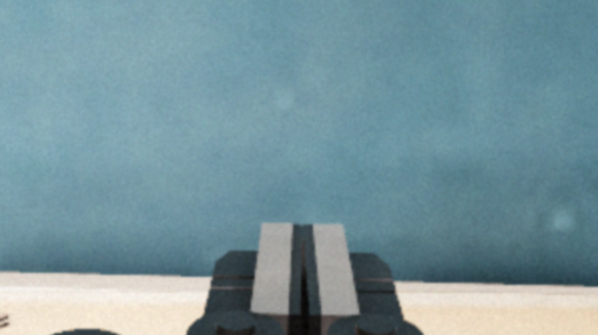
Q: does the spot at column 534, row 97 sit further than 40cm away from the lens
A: No.
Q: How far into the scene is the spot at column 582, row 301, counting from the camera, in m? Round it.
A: 0.21
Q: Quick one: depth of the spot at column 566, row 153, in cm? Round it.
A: 21
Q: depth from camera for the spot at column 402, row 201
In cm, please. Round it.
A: 21
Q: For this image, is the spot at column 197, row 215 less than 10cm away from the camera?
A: No.
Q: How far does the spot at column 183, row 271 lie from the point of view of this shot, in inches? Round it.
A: 9
